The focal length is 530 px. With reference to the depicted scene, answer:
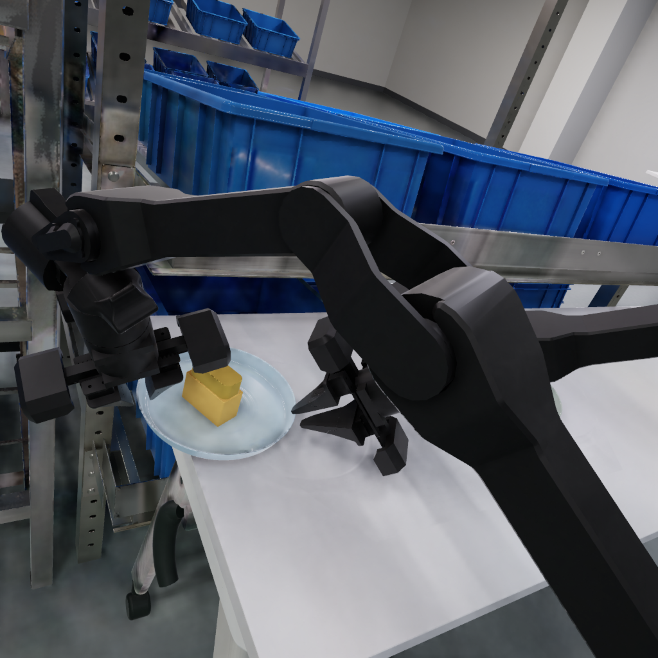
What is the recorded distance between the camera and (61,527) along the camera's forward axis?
123.7 centimetres

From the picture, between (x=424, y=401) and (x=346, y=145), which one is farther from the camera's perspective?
(x=346, y=145)

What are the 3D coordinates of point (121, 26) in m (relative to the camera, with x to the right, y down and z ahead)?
(-0.247, -0.360, 0.626)

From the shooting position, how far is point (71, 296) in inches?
15.34

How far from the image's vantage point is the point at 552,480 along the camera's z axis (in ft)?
0.75

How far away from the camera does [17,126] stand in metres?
1.22

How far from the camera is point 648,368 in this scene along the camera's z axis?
107.5cm

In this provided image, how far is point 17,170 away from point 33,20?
0.82 metres

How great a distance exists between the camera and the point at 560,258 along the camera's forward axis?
1093 mm

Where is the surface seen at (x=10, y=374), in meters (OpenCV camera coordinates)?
(-0.961, 0.139, 1.585)

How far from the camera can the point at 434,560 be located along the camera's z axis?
53.7cm

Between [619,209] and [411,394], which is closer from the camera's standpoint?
[411,394]

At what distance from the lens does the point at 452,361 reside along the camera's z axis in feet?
0.72

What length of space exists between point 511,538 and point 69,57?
1.27m

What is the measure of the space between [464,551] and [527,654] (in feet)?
3.30

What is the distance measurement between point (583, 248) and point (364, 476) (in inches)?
30.99
